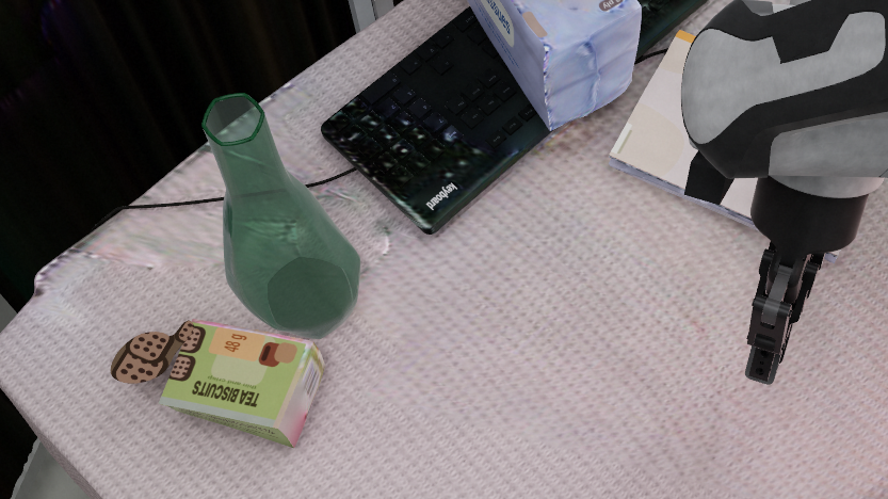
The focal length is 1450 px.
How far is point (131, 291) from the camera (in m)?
1.21
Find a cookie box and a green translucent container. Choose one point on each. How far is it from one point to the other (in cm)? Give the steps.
Cookie box: at (281, 382), depth ≈ 111.9 cm
Green translucent container: at (296, 253), depth ≈ 105.8 cm
Difference across the image ≈ 9.7 cm
Depth difference = 111.9 - 105.8 = 6.1 cm
Total distance = sqrt(difference across the image^2 + depth difference^2) = sqrt(9.7^2 + 6.1^2) = 11.5 cm
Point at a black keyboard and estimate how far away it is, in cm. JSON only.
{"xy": [421, 124], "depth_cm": 124.3}
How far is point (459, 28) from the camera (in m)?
1.28
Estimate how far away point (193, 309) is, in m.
1.20
